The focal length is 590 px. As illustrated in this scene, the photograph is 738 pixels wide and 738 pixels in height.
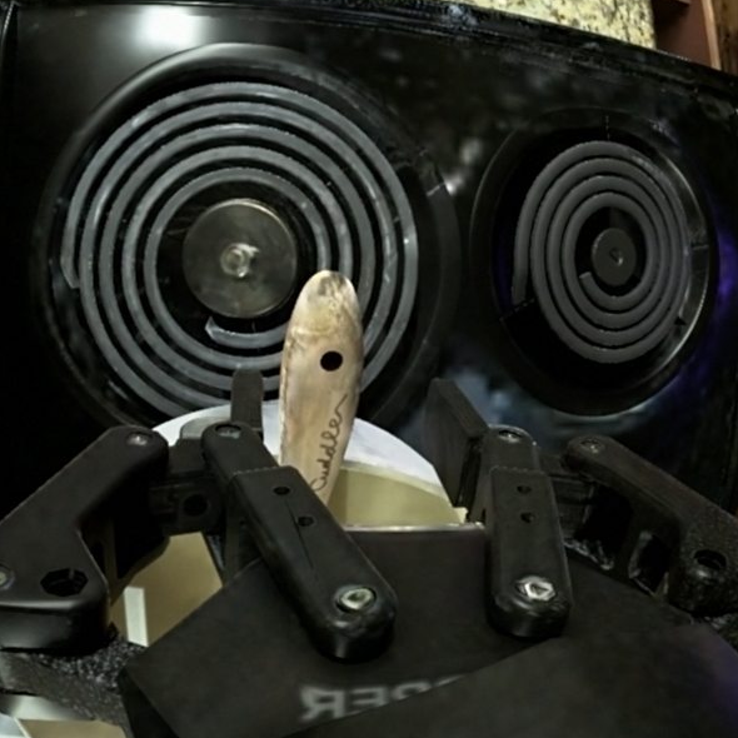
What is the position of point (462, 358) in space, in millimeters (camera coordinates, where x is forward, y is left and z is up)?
(331, -53, 5)

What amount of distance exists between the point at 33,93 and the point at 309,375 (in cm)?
24.2

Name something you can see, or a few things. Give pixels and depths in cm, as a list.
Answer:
- wooden spatula (320, 434): 17.1 cm

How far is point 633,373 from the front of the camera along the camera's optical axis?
371 mm

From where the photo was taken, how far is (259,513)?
8.8 cm

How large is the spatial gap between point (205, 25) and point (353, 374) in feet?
0.76

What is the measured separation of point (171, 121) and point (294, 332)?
0.581 feet

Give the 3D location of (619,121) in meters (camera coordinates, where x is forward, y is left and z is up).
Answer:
(0.334, -0.168, 0.150)

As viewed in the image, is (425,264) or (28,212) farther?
(425,264)

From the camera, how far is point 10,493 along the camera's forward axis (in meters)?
0.29

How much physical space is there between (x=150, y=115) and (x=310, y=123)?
0.276 ft

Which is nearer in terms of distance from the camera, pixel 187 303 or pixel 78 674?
pixel 78 674

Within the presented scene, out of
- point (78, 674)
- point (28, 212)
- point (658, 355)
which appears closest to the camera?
point (78, 674)

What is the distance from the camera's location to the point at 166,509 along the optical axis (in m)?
0.11

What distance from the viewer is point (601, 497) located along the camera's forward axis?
13.6cm

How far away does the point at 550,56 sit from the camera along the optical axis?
1.046 feet

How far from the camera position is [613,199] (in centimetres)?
33.1

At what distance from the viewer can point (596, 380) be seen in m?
0.37
